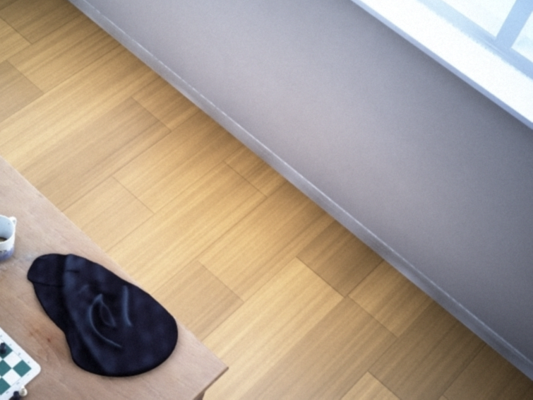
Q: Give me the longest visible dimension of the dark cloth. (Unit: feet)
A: 1.6 ft
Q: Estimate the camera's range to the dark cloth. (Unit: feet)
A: 9.3 ft
